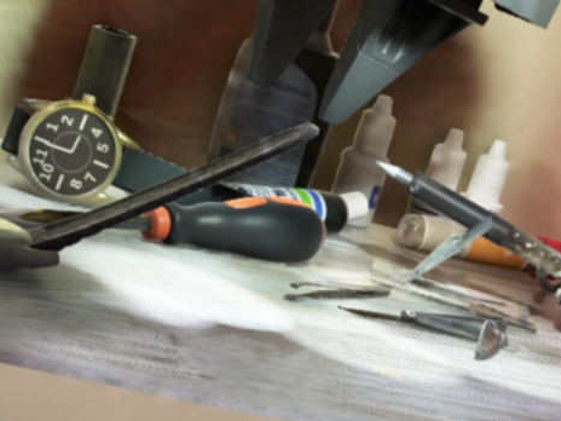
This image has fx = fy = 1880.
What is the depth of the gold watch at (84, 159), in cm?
85.3
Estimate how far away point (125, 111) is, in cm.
99.2
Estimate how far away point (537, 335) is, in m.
0.873
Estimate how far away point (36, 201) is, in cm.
83.8
